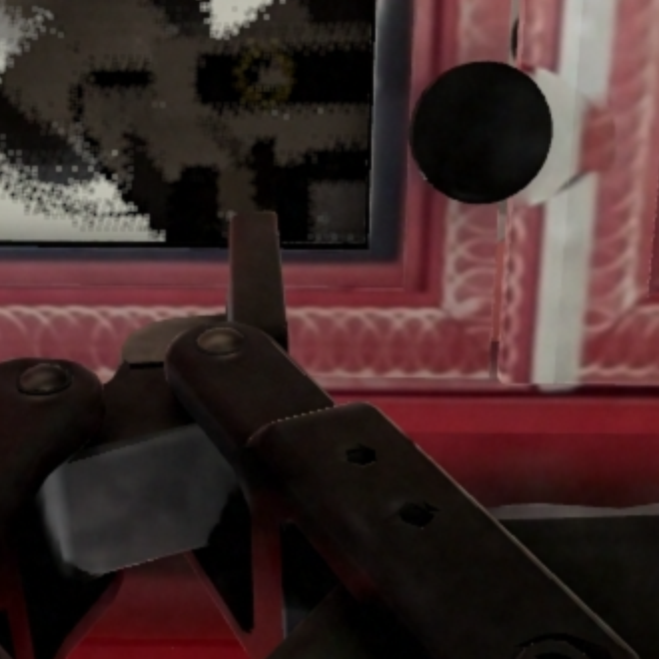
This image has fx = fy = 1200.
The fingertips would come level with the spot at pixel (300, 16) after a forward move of ten centimetres.
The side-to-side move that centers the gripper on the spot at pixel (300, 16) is two centimetres to the left.
